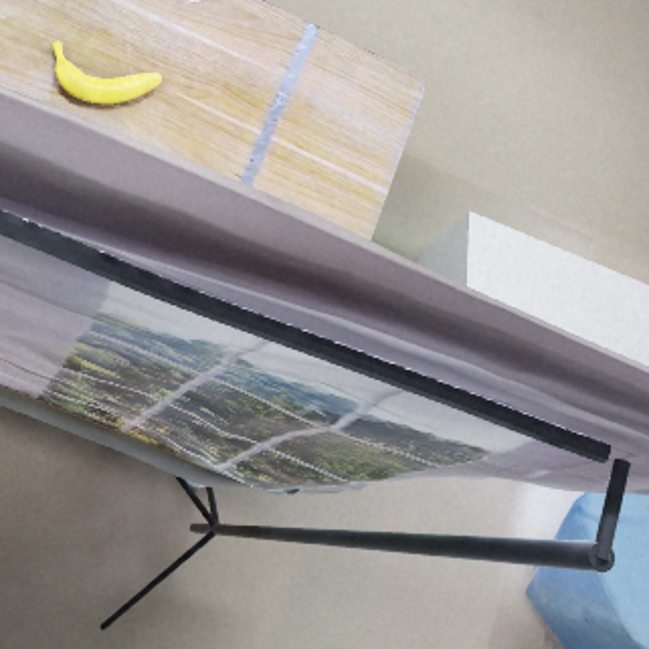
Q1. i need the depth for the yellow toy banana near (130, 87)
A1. ~1.48 m

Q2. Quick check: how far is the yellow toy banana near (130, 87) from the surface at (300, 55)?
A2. ~0.30 m

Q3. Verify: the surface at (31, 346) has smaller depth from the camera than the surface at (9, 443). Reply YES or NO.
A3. YES

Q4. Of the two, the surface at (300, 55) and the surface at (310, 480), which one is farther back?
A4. The surface at (300, 55)

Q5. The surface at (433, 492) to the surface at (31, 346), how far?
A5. ~1.55 m

